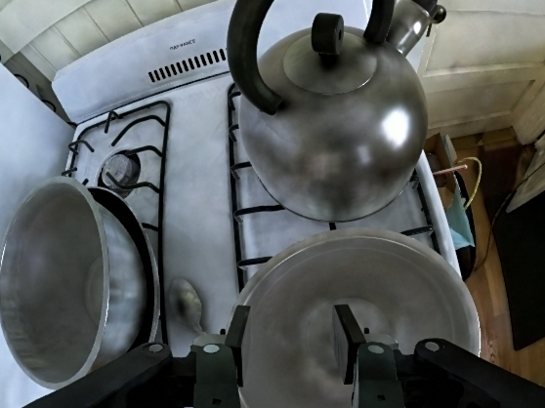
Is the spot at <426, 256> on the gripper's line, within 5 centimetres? no
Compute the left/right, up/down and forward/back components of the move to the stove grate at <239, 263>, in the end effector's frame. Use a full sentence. Shift 5.1 centimetres to the left, 2.4 centimetres down and 16.2 centimetres forward.
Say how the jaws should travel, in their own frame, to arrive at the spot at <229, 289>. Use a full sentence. It's 6.7 centimetres to the left, 6.2 centimetres down and 17.8 centimetres forward in the gripper's frame.
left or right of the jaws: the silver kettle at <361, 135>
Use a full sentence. In this image, the silver kettle at <361, 135> sits on the gripper's right.
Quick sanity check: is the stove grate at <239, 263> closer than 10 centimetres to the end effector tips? no
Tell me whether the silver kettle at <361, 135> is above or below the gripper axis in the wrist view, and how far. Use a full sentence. In the wrist view, the vertical jog that puts the tool tip in line with the silver kettle at <361, 135> is 9.6 centimetres up.
